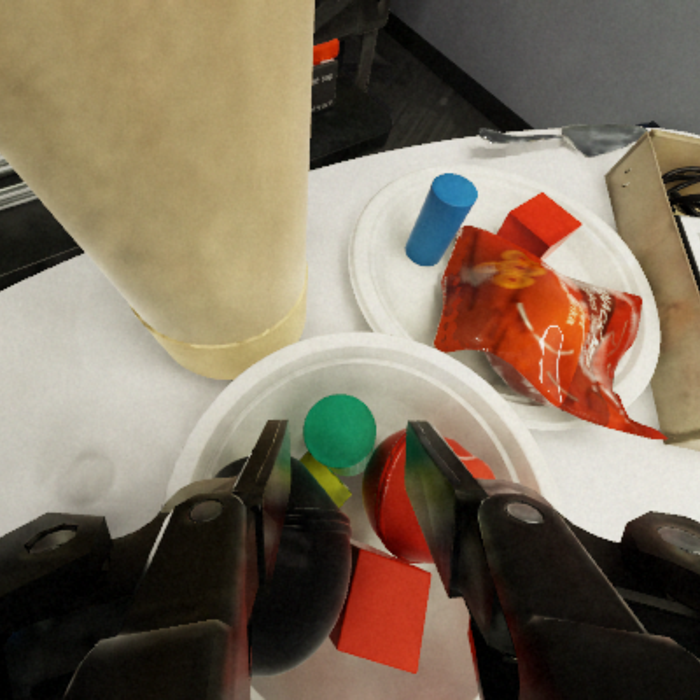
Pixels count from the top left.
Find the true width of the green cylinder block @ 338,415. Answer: approx. 0.030 m
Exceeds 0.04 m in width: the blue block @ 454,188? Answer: no
